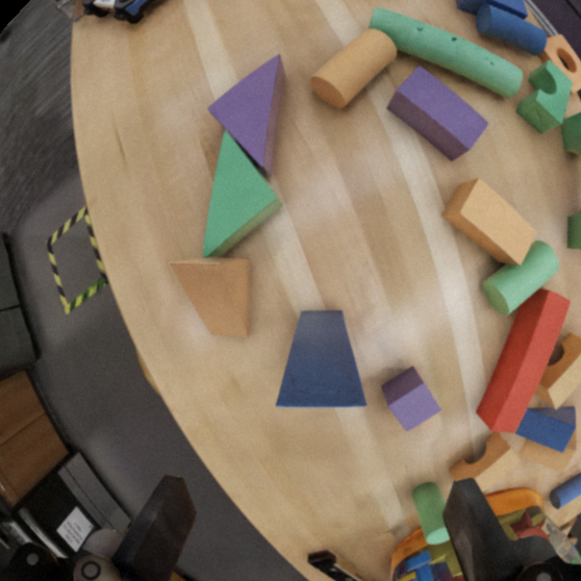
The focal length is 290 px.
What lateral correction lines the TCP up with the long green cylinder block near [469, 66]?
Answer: Right by 5.2 in.
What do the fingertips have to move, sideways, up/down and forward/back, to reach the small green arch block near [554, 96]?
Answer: Right by 9.0 in / up by 9.7 in / forward by 5.5 in.
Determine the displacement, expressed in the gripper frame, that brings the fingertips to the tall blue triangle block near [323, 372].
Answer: Right by 0.0 in / up by 0.7 in / forward by 2.1 in.
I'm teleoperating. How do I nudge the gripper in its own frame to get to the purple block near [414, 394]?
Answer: Right by 3.1 in / down by 1.7 in / forward by 5.4 in.
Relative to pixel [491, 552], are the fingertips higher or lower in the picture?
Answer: Higher.
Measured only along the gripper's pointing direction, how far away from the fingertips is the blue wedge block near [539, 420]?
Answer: 6.3 in.
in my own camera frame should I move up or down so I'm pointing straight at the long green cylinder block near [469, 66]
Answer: Up.
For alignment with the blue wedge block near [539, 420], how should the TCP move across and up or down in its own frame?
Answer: Right by 10.2 in / down by 4.4 in.
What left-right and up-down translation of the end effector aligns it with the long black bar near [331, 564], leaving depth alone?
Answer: Right by 0.4 in / down by 14.6 in.
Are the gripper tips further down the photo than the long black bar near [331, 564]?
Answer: No.
